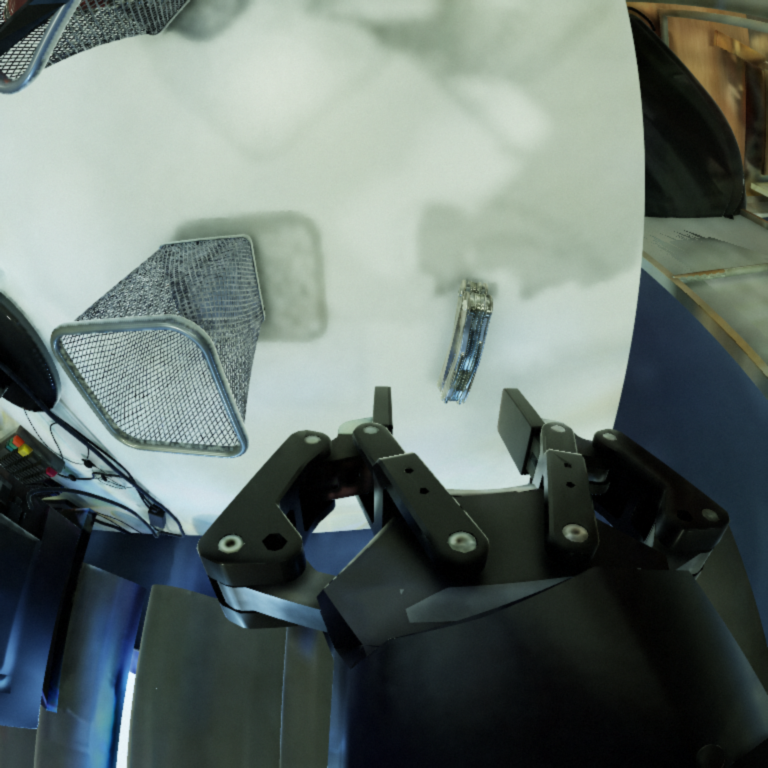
- How far is the grey mesh organiser near column 156, row 28 from the end of the gripper fingers? Reply in plain English.
- Around 0.246 metres to the grey mesh organiser near column 156, row 28.
- distance gripper fingertips→the spot at column 40, row 178? Reply in plain English.
- Around 0.317 metres to the spot at column 40, row 178.
- Looking at this frame, how far are the fingertips from the spot at column 525, row 11? Reply in plain English.
- The gap is 0.208 metres.
- Tell me which way, left or right, the TCP should go for the spot at column 179, row 466. Reply in plain English.
- Left, judging by the image.
- Based on the hand-eye camera, up or down to aim at the spot at column 179, row 466? Reply in plain English.
- Down.
- How far does the hand need to go straight ahead to be even with the spot at column 179, row 466? Reply in plain English.
- 0.216 metres along the approach axis.
